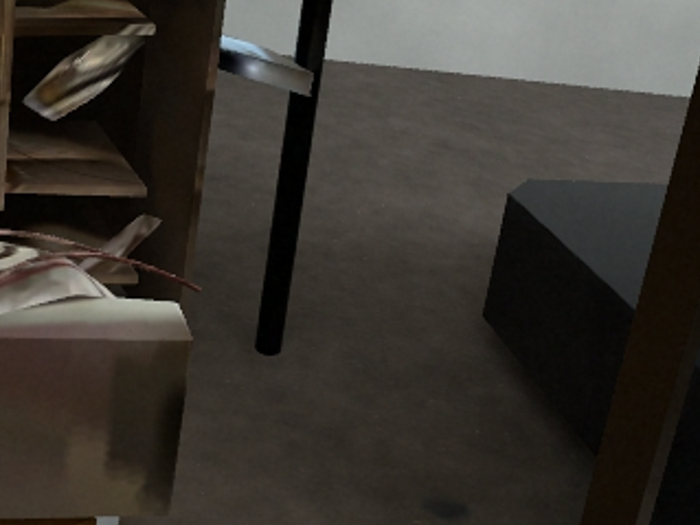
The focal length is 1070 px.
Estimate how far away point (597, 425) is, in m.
1.337
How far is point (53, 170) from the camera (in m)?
1.351
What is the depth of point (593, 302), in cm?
136.0
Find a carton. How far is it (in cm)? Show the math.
Position in the image: (77, 372)
Edges: (51, 301), (51, 517)
Apparent size = 517 - 301 = 216 px
Real size ≈ 10.7 cm
Depth = focal length · real size / apparent size = 1070 · 10.7 / 216 = 53.0 cm
